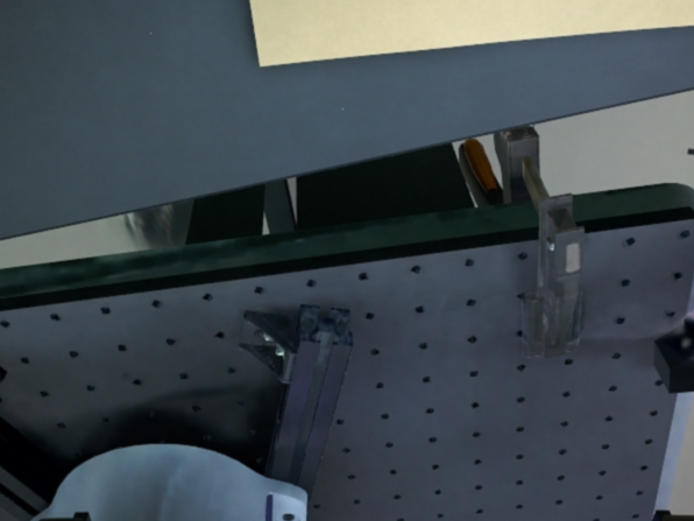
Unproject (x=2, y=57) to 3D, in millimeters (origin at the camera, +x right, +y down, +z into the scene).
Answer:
(-160, -94, 341)

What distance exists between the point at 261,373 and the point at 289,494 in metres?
0.08

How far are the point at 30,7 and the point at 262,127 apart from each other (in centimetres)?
11.7

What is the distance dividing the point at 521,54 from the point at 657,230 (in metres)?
0.13

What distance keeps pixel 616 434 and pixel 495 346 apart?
129 mm

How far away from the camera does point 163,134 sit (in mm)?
369

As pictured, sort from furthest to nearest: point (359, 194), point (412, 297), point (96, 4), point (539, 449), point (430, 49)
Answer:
point (359, 194) → point (539, 449) → point (412, 297) → point (430, 49) → point (96, 4)

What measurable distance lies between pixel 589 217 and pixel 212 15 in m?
0.23

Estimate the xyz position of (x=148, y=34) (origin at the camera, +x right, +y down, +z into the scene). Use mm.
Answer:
(-92, -104, 339)

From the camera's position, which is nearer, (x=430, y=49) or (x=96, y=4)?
(x=96, y=4)

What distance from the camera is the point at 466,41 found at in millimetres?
346

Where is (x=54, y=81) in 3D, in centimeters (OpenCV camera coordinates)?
(-14.0, -8.5, 34.9)

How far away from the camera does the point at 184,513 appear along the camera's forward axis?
1.391 ft

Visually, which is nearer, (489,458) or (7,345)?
(7,345)

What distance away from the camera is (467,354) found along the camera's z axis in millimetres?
458

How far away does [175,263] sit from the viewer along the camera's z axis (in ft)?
1.43

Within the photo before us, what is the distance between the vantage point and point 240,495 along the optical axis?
1.475 ft

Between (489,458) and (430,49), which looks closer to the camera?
(430,49)

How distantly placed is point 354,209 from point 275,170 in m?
0.50

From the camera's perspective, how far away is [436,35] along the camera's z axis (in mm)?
343

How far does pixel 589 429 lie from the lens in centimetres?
50.7

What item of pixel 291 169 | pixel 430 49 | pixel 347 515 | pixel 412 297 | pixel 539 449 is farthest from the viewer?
pixel 347 515

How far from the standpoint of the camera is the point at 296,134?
0.37 meters
